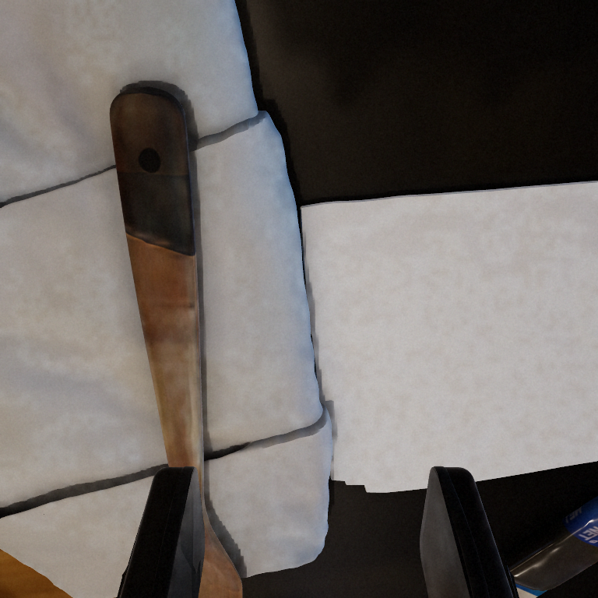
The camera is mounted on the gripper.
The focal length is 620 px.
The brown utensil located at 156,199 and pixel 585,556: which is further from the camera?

pixel 585,556

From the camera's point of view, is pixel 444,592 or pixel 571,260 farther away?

pixel 571,260

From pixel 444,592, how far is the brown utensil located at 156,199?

0.146 metres

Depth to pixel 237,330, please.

0.242 metres

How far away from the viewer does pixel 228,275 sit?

0.227 metres

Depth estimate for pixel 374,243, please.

0.238 metres

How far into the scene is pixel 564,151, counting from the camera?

0.221 metres

